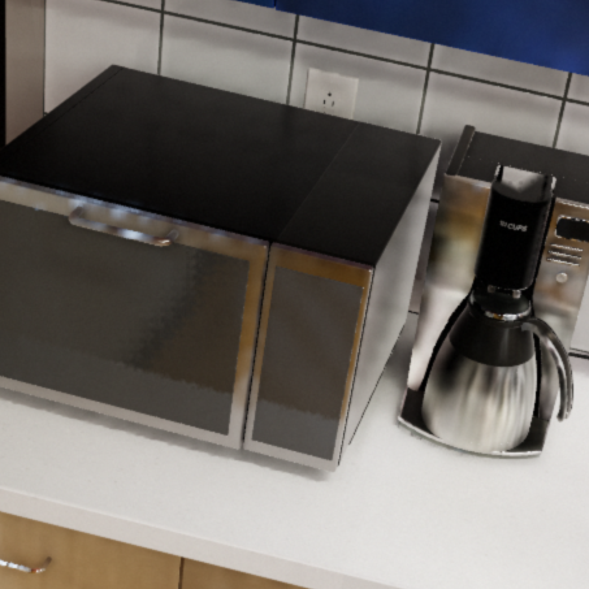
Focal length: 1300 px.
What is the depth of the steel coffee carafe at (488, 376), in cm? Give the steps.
Physical span ≈ 19.3 cm
Edges: (433, 365), (573, 395)
Apparent span = √((573 − 433)² + (395 − 365)²) = 143 px
Depth = focal length × physical span / apparent span = 1300 × 19.3 / 143 = 175.5 cm
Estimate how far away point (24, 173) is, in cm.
157.4
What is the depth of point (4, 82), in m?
2.294
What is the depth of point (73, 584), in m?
1.657
